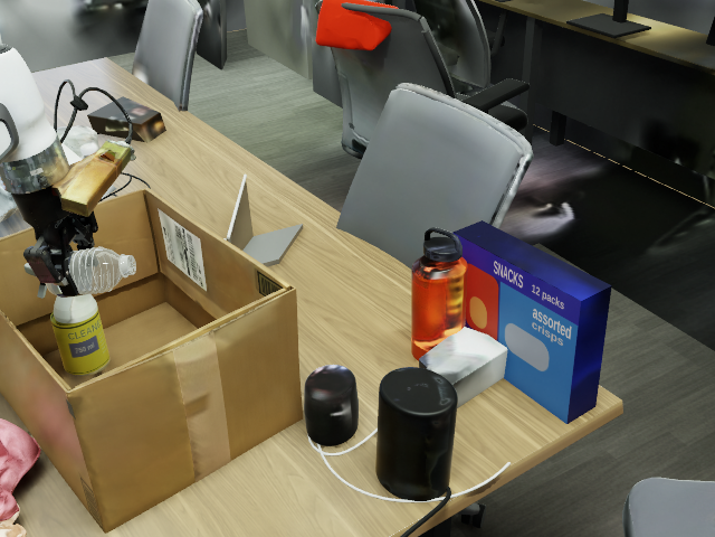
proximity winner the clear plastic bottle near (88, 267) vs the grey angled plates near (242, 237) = the clear plastic bottle
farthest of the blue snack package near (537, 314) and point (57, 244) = the blue snack package near (537, 314)
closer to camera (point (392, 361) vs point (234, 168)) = point (392, 361)
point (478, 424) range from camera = 4 ft
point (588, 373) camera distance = 4 ft
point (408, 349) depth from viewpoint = 5 ft
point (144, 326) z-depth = 5 ft
